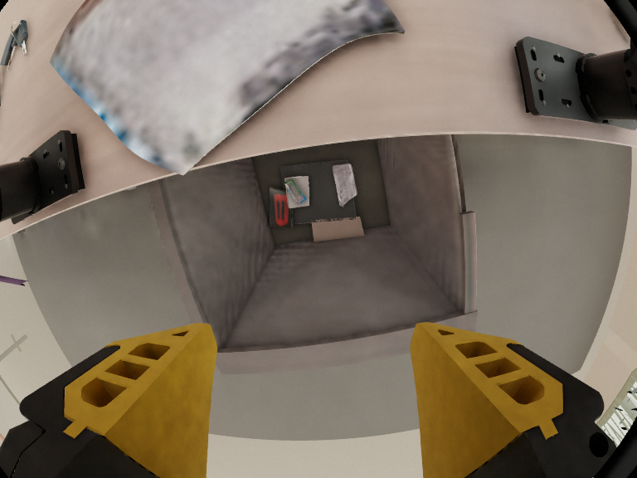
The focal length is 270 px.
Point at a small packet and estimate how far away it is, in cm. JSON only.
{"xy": [345, 184], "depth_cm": 78.6}
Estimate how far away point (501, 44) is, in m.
0.15
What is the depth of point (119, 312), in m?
1.20
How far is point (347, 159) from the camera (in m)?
0.82
